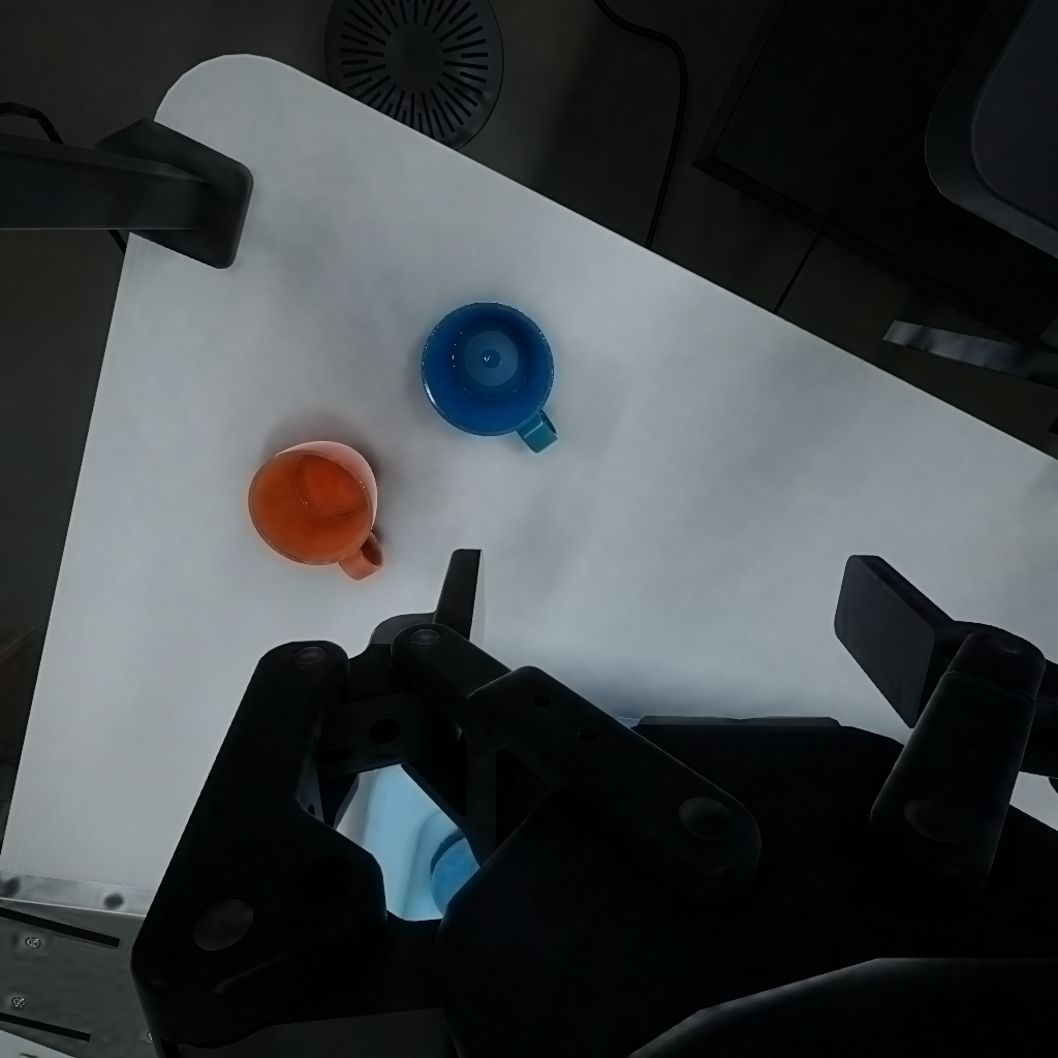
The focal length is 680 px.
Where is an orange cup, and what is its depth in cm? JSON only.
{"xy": [294, 502], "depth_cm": 35.6}
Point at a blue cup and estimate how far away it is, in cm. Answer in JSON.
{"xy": [474, 381], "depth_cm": 33.8}
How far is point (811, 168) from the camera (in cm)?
71.2
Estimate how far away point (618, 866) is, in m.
0.076
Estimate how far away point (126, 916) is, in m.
0.457
